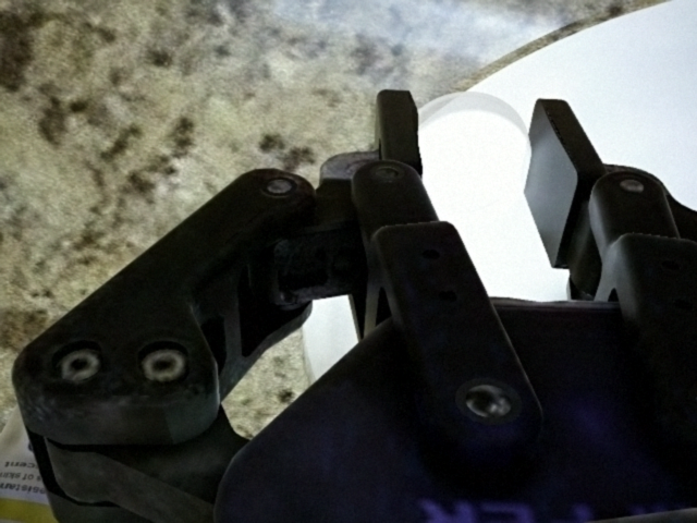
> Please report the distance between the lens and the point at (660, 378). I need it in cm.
8.5 cm
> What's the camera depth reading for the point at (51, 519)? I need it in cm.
26.4 cm
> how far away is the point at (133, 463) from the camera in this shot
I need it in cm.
8.7 cm
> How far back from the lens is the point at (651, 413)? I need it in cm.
8.5 cm
